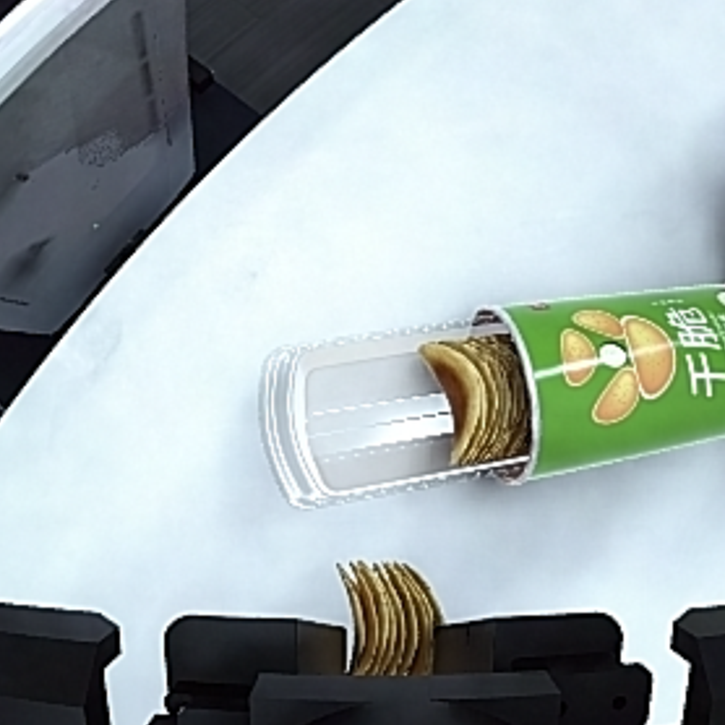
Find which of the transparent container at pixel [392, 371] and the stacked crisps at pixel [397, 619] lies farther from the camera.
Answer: the transparent container
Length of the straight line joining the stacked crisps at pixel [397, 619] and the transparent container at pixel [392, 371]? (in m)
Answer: around 0.109 metres
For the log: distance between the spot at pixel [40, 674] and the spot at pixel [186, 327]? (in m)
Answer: around 0.182 metres
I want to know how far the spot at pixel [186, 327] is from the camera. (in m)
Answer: around 0.262 metres
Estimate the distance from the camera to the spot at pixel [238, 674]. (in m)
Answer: around 0.120 metres
